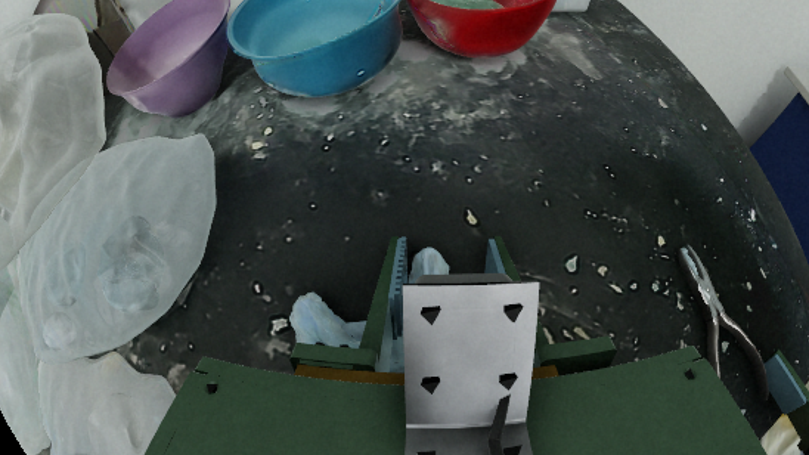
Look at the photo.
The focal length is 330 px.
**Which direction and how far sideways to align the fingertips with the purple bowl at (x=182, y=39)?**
Left: 9.9 inches.

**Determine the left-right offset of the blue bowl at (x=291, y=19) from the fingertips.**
Left: 5.0 inches.

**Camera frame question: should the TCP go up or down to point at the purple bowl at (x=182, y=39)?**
Up.

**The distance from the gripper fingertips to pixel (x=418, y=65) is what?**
6.5 inches.

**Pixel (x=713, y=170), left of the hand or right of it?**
Right.

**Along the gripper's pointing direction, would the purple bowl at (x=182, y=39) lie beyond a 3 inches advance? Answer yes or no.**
Yes.

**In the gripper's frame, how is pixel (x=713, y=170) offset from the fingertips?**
Right: 9.1 inches, up: 1.2 inches, forward: 2.2 inches.

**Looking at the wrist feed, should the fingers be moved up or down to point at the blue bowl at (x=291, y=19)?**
Up.

